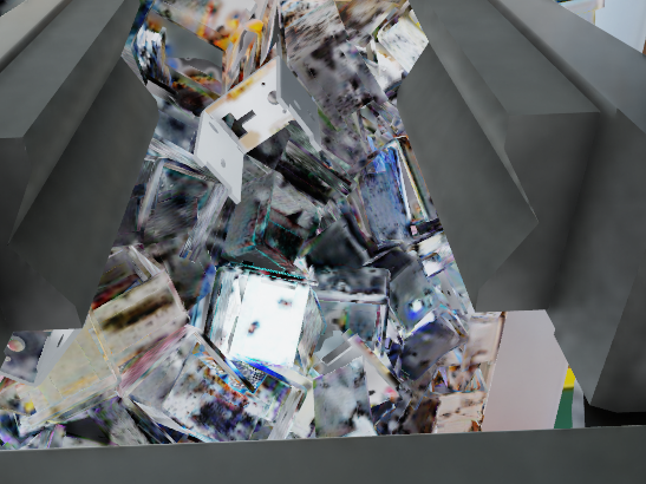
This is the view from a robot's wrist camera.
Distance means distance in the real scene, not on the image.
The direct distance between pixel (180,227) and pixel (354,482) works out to 22.3 centimeters.
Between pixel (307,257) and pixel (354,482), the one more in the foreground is pixel (354,482).
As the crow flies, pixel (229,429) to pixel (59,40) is 19.2 centimeters.
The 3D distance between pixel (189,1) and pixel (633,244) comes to 20.1 centimeters.
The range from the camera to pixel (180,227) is 23.9 centimeters.
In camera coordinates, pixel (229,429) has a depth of 24.2 centimeters.
